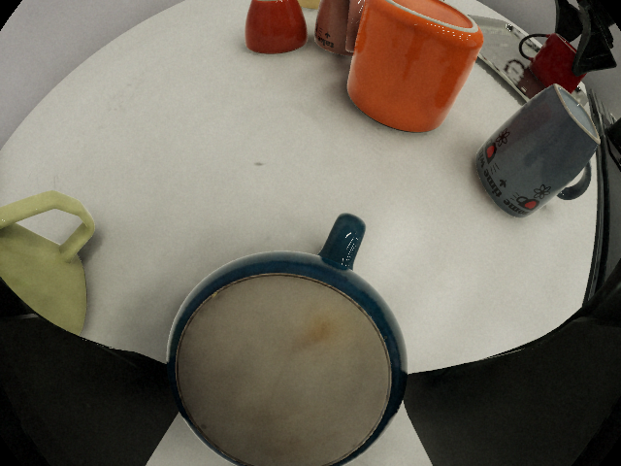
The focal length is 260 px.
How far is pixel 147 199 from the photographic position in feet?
0.488

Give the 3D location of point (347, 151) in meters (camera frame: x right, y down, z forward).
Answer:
(0.025, -0.054, 0.164)

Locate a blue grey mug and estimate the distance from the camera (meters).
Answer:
(559, 126), 0.086 meters

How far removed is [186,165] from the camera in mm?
158

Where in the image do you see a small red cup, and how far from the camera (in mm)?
[279, 28], 179 mm

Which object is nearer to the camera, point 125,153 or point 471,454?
point 471,454

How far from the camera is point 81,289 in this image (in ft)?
0.390

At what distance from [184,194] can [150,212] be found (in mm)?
27

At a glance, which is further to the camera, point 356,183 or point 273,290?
point 356,183

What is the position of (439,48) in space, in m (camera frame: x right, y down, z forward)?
(0.072, -0.103, 0.103)

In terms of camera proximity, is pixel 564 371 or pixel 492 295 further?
pixel 492 295

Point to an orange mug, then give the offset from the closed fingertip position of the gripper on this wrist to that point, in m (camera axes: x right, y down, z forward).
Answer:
[423, 49], offset (0.069, -0.155, 0.024)

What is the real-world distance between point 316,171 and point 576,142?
6.59 inches

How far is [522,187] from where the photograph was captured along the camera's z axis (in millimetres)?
127

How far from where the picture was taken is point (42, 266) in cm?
8.7

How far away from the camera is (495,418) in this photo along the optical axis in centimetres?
3.4

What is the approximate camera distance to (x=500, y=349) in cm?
12.0

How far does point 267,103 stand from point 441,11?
0.148 meters

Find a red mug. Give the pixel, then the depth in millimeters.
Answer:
(545, 65), 209 millimeters

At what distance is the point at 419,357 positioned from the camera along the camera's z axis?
12.1 cm

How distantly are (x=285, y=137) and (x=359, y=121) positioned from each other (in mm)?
56
